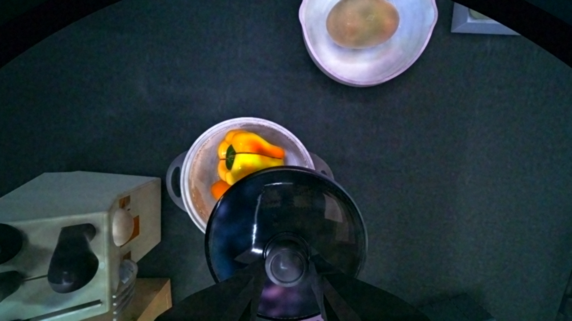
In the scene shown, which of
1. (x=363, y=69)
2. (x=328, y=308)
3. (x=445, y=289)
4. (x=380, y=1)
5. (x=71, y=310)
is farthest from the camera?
(x=445, y=289)

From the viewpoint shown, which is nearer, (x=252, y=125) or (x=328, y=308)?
(x=328, y=308)

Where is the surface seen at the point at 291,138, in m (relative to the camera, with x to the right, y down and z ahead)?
(0.005, -0.019, 0.185)

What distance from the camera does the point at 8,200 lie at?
14.6cm

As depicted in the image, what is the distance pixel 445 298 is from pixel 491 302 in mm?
56

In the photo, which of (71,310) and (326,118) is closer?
(71,310)

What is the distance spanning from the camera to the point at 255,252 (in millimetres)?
146

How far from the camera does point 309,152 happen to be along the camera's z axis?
19.1 cm

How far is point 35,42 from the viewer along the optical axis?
11mm

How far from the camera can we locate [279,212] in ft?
0.474

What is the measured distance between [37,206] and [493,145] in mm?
402

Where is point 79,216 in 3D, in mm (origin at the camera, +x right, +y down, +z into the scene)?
(-126, 35, 133)

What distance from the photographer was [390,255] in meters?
0.254

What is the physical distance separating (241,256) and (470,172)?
258 millimetres

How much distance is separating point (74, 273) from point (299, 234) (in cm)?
11.2

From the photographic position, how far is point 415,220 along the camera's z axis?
24.9 cm

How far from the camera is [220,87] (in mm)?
230
